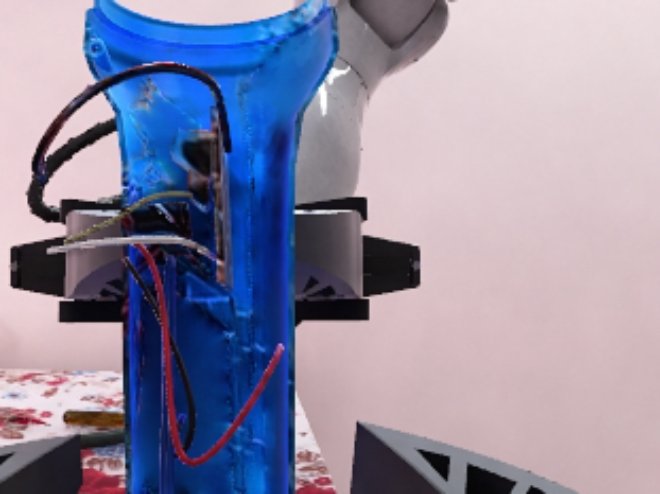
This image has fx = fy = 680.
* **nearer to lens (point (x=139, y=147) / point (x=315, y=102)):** Point (x=139, y=147)
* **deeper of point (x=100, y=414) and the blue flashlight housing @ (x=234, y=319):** Point (x=100, y=414)
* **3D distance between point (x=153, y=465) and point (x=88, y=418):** 0.500 m
